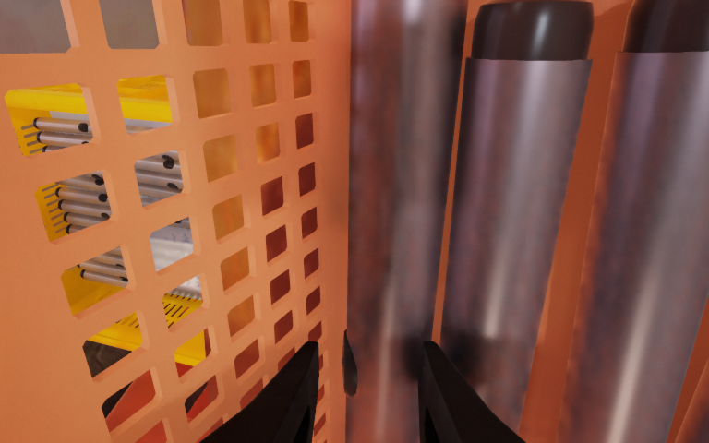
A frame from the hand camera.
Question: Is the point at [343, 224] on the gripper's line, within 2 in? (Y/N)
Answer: Y.

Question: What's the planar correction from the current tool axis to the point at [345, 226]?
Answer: Left 0.3 in, up 1.1 in.

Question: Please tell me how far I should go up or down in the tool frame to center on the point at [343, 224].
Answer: Up 1.2 in.

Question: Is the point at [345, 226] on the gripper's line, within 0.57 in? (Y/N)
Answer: N.

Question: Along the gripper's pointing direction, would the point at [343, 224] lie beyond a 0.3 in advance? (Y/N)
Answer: Y.

